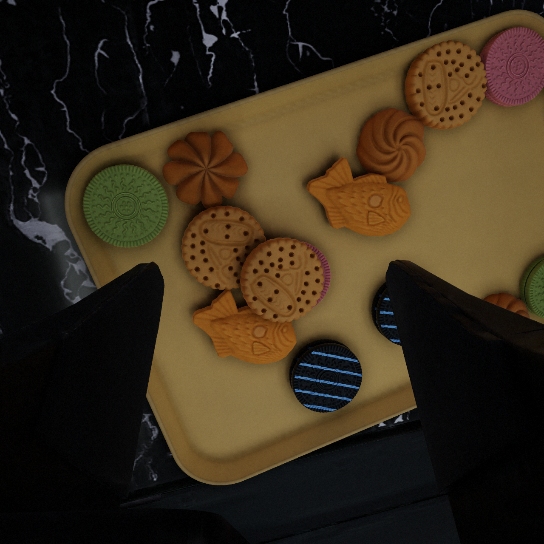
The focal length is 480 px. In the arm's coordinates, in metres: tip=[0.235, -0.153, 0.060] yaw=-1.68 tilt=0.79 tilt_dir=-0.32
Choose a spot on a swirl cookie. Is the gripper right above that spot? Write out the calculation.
Swirl cookie: at (385, 138)
Going straight down, the gripper lands at: (227, 216)
Offset right in the picture ~ 0.093 m
Offset up in the picture ~ 0.040 m
Picture right, in the arm's axes = (cos(yaw), sin(yaw)) = (cos(-1.68), sin(-1.68)) = (-0.109, -0.994)
Picture up, in the arm's axes = (-sin(yaw), cos(yaw)) = (0.994, -0.109)
Move = offset right * picture right + offset up * picture up = 0.093 * (-0.109, -0.994) + 0.040 * (0.994, -0.109) = (0.030, -0.097) m
Target = tip + move = (0.235, -0.153) + (0.030, -0.097) = (0.265, -0.250) m
Distance to move = sqrt(0.030**2 + (-0.097)**2) = 0.102 m
Lined up (within 0.02 m)? 0.102 >= 0.02, so no
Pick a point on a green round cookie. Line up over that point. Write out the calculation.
Green round cookie: at (135, 213)
Going straight down, the gripper lands at: (227, 216)
Offset right in the picture ~ -0.051 m
Offset up in the picture ~ 0.004 m
Picture right, in the arm's axes = (cos(yaw), sin(yaw)) = (cos(-1.68), sin(-1.68)) = (-0.109, -0.994)
Picture up, in the arm's axes = (-sin(yaw), cos(yaw)) = (0.994, -0.109)
Move = offset right * picture right + offset up * picture up = -0.051 * (-0.109, -0.994) + 0.004 * (0.994, -0.109) = (0.010, 0.050) m
Target = tip + move = (0.235, -0.153) + (0.010, 0.050) = (0.245, -0.103) m
Distance to move = sqrt(0.010**2 + 0.050**2) = 0.051 m
Already lined up (within 0.02 m)? 0.051 >= 0.02, so no
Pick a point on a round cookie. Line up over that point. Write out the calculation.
Round cookie: at (274, 265)
Going straight down, the gripper lands at: (227, 216)
Offset right in the picture ~ 0.024 m
Offset up in the picture ~ -0.029 m
Picture right, in the arm's axes = (cos(yaw), sin(yaw)) = (cos(-1.68), sin(-1.68)) = (-0.109, -0.994)
Picture up, in the arm's axes = (-sin(yaw), cos(yaw)) = (0.994, -0.109)
Move = offset right * picture right + offset up * picture up = 0.024 * (-0.109, -0.994) + (-0.029) * (0.994, -0.109) = (-0.031, -0.021) m
Target = tip + move = (0.235, -0.153) + (-0.031, -0.021) = (0.204, -0.174) m
Distance to move = sqrt((-0.031)**2 + (-0.021)**2) = 0.037 m
Already lined up (within 0.02 m)? 0.037 >= 0.02, so no
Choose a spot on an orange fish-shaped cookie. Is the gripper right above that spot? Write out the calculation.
Orange fish-shaped cookie: at (348, 203)
Going straight down, the gripper lands at: (227, 216)
Offset right in the picture ~ 0.071 m
Offset up in the picture ~ 0.004 m
Picture right, in the arm's axes = (cos(yaw), sin(yaw)) = (cos(-1.68), sin(-1.68)) = (-0.109, -0.994)
Picture up, in the arm's axes = (-sin(yaw), cos(yaw)) = (0.994, -0.109)
Move = offset right * picture right + offset up * picture up = 0.071 * (-0.109, -0.994) + 0.004 * (0.994, -0.109) = (-0.004, -0.071) m
Target = tip + move = (0.235, -0.153) + (-0.004, -0.071) = (0.231, -0.224) m
Distance to move = sqrt((-0.004)**2 + (-0.071)**2) = 0.071 m
Lined up (within 0.02 m)? 0.071 >= 0.02, so no
